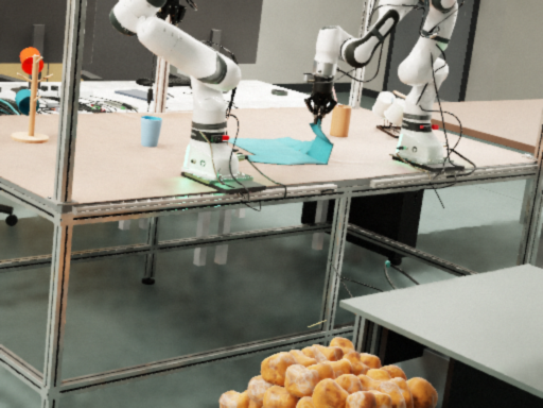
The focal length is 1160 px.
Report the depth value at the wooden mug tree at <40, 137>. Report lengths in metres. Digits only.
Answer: 4.12
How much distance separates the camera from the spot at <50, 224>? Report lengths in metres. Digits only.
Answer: 5.82
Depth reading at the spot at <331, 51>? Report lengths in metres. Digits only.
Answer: 4.23
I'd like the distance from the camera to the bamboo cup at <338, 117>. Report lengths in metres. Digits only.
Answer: 4.86
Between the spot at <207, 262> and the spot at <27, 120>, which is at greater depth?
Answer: spot at <207, 262>
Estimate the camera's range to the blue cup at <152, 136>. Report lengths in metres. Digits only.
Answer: 4.23
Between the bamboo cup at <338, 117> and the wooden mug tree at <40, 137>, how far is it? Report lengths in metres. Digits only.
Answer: 1.34
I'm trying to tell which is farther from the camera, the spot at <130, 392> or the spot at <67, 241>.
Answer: spot at <130, 392>
